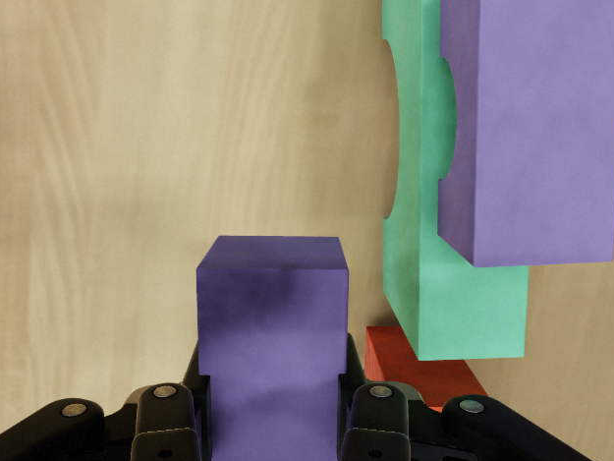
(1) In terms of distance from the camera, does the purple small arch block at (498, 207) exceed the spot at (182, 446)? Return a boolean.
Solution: true
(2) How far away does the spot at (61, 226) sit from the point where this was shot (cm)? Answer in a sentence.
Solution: The spot at (61, 226) is at a depth of 26.0 cm.
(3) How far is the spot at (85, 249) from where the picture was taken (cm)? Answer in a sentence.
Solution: Looking through the camera, the spot at (85, 249) is about 26.3 cm away.
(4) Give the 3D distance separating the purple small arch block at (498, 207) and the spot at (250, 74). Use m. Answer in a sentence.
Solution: Taking depth into account, the purple small arch block at (498, 207) and the spot at (250, 74) are 0.138 m apart.
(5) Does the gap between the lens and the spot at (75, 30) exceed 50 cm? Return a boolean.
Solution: false
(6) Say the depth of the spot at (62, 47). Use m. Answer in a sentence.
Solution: The camera is separated from the spot at (62, 47) by 0.243 m.
